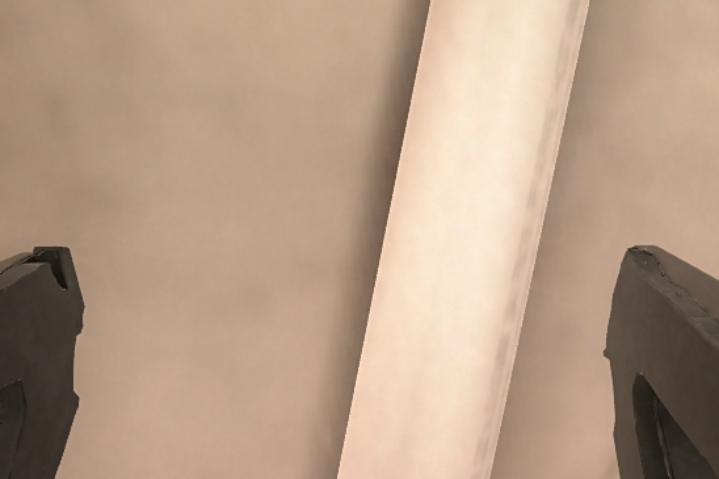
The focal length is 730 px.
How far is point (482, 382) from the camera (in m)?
0.138
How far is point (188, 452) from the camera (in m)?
0.160
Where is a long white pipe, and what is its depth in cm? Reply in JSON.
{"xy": [425, 307], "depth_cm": 13.6}
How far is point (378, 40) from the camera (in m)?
0.159
